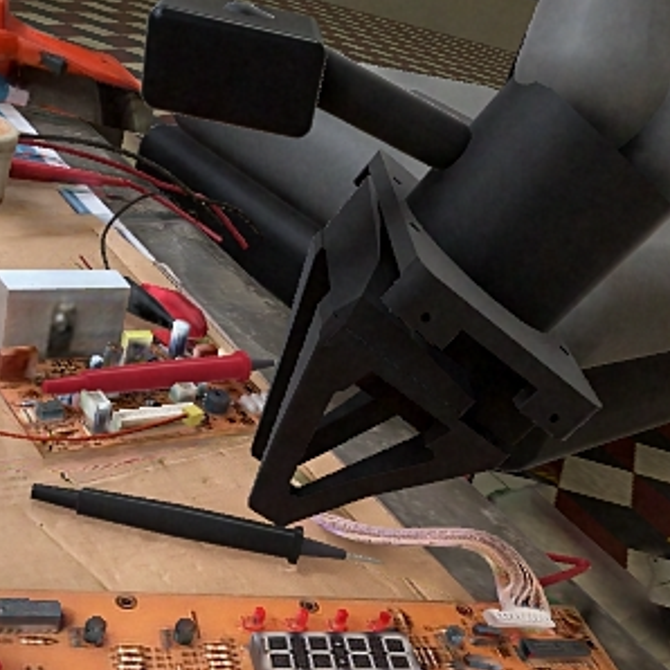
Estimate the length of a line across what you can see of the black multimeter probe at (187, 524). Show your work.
True size ≈ 12.2 cm
Edge pixels: (31, 495), (379, 561)
Size in pixels = √((379 − 31)² + (561 − 495)²) = 354 px
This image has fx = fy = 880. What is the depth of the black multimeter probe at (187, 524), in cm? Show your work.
Distance = focal length × true size / size in pixels = 880 × 12.2 / 354 = 30.3 cm
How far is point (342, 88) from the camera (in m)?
0.220
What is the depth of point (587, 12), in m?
0.210
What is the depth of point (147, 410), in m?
0.342
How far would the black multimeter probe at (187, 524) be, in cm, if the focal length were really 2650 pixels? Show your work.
Distance = focal length × true size / size in pixels = 2650 × 12.2 / 354 = 91.3 cm
